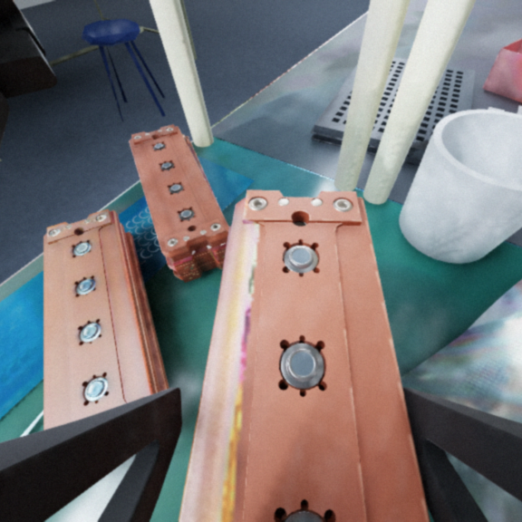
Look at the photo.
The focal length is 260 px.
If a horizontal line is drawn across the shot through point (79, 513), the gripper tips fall above it.
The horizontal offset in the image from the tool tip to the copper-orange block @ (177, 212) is 10.1 cm left.
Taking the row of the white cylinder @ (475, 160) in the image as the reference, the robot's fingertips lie below it.
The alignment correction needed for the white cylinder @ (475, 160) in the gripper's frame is 19.7 cm right and 13.0 cm up.
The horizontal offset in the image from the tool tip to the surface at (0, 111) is 14.4 cm left.
